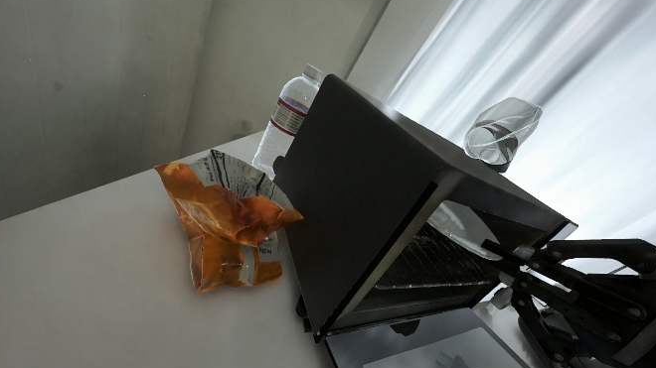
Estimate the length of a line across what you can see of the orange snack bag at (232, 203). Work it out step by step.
True size ≈ 14.5 cm
Edges: (214, 149), (259, 284)
Size in pixels = sqrt((259 - 214)^2 + (284 - 149)^2) = 142 px
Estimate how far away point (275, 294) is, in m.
0.24
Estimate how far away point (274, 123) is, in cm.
34.7
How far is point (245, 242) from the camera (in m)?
0.21
